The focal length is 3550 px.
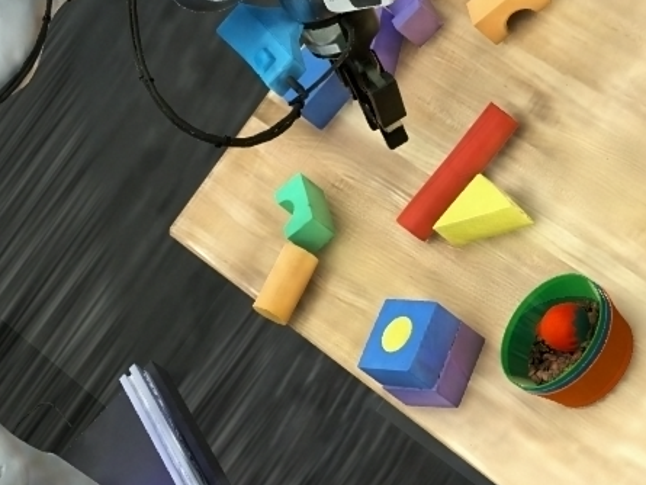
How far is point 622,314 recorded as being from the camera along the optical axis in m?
3.333

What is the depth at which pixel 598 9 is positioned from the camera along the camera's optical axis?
3.588 m

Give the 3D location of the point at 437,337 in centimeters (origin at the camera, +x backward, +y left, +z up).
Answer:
(-340.7, -11.0, -9.1)

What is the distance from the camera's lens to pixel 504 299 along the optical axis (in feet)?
11.352

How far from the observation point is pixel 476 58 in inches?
145.08

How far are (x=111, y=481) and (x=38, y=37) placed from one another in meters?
0.768

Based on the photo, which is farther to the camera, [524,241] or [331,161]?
[331,161]

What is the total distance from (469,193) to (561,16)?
0.768ft

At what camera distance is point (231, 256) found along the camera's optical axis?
12.485 ft

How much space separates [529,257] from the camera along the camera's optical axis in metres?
3.467

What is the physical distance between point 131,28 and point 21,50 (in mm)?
122

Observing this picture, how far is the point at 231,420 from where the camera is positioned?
17.461 feet

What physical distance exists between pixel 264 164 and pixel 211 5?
55.5 cm

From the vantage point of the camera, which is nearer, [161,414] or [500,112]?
[500,112]

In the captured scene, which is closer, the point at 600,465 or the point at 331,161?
the point at 600,465

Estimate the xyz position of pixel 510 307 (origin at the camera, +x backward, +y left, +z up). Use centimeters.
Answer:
(-344.9, -18.2, -6.3)

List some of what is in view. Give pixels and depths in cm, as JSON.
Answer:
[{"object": "small green block", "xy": [302, 204], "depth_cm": 369.7}, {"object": "red toy", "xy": [566, 323], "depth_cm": 328.2}, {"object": "orange bowl", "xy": [616, 356], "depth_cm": 326.8}, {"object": "yellow triangular block", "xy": [487, 219], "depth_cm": 349.5}, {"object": "red cylinder block", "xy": [472, 143], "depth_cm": 356.1}, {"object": "blue block", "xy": [375, 360], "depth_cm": 342.6}]

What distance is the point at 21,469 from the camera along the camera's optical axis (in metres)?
3.465
